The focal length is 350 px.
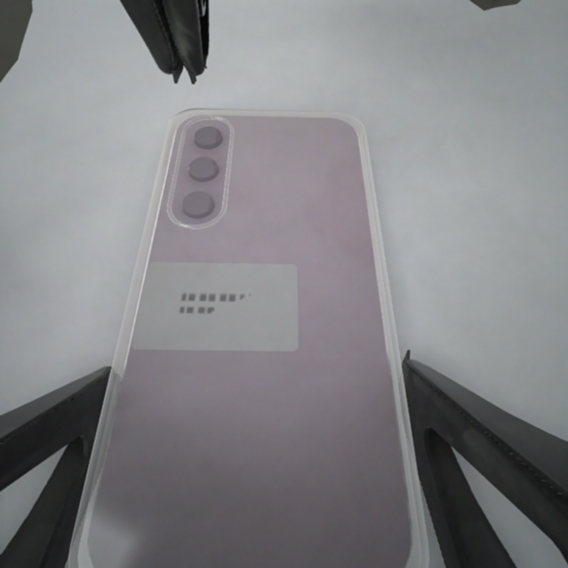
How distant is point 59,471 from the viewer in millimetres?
83

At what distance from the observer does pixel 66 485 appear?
3.19 inches

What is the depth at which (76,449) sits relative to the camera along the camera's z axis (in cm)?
8.6

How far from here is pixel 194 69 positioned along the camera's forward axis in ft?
0.30

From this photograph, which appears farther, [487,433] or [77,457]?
[77,457]

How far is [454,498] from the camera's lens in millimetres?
79

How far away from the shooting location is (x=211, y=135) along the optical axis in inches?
5.13

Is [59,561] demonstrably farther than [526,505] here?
Yes

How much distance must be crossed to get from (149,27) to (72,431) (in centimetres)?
9.2

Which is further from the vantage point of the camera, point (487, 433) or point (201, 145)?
point (201, 145)

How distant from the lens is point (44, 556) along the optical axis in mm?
71

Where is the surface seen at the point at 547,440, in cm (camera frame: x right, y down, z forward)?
(4.3, 2.5, 5.7)

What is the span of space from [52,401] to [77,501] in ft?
0.08

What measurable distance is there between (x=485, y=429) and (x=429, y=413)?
0.02 meters

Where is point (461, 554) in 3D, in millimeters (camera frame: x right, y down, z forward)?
(36, 55, 71)

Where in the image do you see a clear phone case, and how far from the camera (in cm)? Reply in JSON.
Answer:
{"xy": [293, 374], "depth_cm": 9.0}

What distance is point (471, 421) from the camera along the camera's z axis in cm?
6.5
